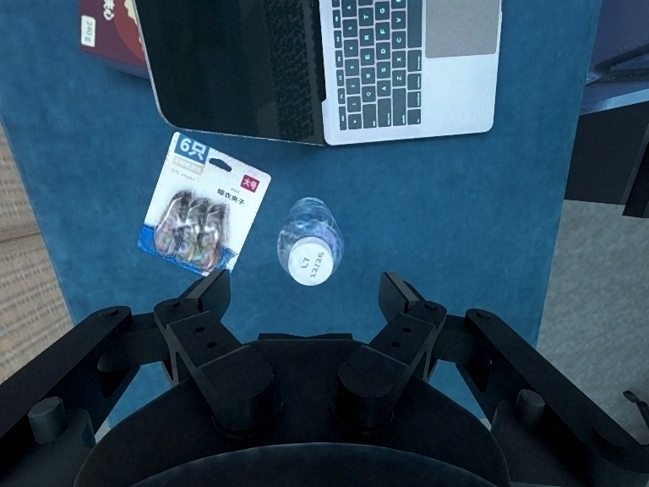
From the camera's point of view, how much farther is the point at [411, 80] than the point at [104, 471]? (in millimetres) Just the number. 256
For this image, determine the depth of the point at [178, 348]. (in millimetres) Just the number. 70
nearer the camera? the point at [455, 334] or the point at [383, 277] point at [455, 334]
depth from camera for the point at [499, 404]
(in millimetres) Just the number. 68
What is the distance between the camera and the point at [108, 375]? (in millimetres) Just the number. 87
